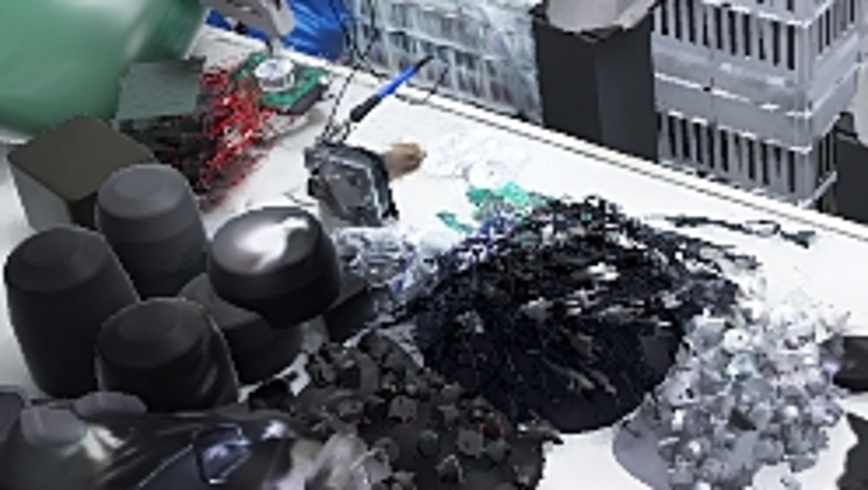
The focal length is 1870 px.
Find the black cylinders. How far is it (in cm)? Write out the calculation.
Position in the image: (78, 323)
Opposite edges: (28, 367), (311, 213)
Size in the image = sqrt((311 - 28)^2 + (367 - 213)^2) = 322 px
True size: about 42.9 cm
Distance from the camera = focal length * true size / size in the image = 1870 * 42.9 / 322 = 249.1 cm
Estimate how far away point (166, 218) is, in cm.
248.3
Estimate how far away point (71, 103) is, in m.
2.857
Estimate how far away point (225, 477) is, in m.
2.236
